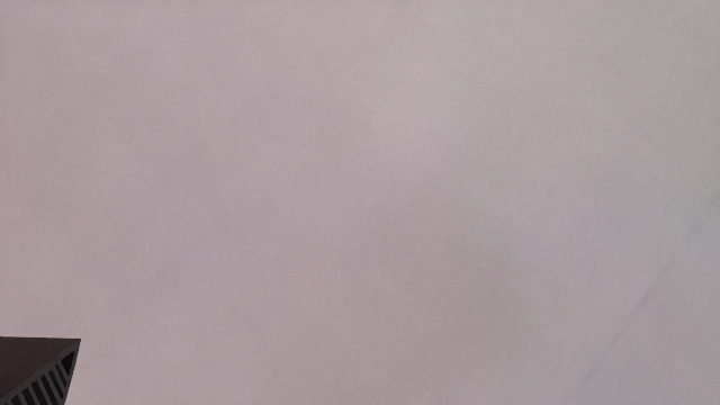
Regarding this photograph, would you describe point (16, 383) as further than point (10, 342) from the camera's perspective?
No

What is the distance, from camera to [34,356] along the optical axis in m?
0.149

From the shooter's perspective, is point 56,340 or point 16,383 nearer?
point 16,383

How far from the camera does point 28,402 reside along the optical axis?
0.141 m

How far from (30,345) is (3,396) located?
2.4cm

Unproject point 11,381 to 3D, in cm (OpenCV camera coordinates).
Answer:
(-6.4, 3.3, 13.7)

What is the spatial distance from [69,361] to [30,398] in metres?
0.015

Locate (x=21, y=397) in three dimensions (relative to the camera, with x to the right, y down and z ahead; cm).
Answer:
(-6.2, 3.6, 13.7)

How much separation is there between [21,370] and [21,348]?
0.042 ft

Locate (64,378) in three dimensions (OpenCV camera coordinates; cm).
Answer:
(-6.0, 3.6, 15.2)

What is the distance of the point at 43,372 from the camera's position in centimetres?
14.4

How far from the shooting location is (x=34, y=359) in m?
0.147

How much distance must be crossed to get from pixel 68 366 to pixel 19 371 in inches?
0.55

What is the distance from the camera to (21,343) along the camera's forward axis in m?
0.156

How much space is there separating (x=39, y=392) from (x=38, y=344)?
0.014m

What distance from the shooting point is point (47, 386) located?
146mm

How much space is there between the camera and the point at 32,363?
0.475 ft

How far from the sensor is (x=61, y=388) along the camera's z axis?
5.92 inches

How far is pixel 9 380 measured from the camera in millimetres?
137
